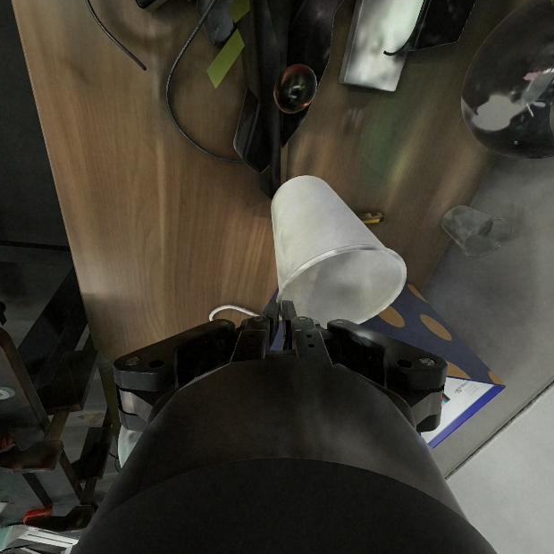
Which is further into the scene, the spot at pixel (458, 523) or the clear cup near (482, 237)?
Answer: the clear cup near (482, 237)
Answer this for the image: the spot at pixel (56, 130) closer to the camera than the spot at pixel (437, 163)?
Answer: yes
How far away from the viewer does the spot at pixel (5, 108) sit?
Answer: 77.8 cm
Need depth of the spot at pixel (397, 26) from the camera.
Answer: 30.9 cm
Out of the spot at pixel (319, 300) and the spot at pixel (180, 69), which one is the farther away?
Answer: the spot at pixel (180, 69)
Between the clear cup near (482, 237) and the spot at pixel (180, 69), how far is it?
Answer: 48.9 cm
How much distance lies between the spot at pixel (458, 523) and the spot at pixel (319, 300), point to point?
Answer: 20.9 cm
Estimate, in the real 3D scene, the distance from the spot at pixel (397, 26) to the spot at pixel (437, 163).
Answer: 19.3 cm
